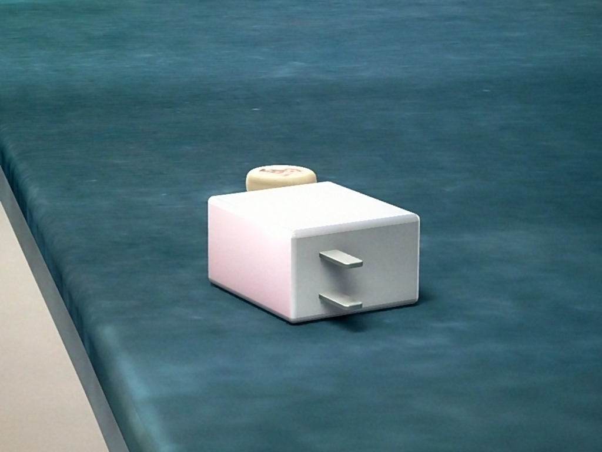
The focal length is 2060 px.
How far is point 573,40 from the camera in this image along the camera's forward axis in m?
1.13

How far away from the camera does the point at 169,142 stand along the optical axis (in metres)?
0.86

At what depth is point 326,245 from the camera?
24.02 inches

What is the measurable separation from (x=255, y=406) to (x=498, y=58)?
56.0 centimetres

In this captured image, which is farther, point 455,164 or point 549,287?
point 455,164

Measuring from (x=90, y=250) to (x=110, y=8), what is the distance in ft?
1.89

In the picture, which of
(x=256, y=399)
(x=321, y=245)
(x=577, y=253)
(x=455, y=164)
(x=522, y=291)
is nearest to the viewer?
(x=256, y=399)

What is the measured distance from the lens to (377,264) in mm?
621

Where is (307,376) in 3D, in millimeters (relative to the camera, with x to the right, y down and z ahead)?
(2, 41, 565)

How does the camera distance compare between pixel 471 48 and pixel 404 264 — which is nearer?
pixel 404 264

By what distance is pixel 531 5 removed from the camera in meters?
1.27

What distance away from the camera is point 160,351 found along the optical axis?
58.6 centimetres

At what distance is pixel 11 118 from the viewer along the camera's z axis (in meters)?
0.91

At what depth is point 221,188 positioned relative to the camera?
2.569ft

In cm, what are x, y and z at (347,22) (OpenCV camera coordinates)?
(2.7, -11.9, 120.3)

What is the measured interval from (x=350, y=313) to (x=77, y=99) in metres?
0.36

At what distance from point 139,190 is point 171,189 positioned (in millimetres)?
12
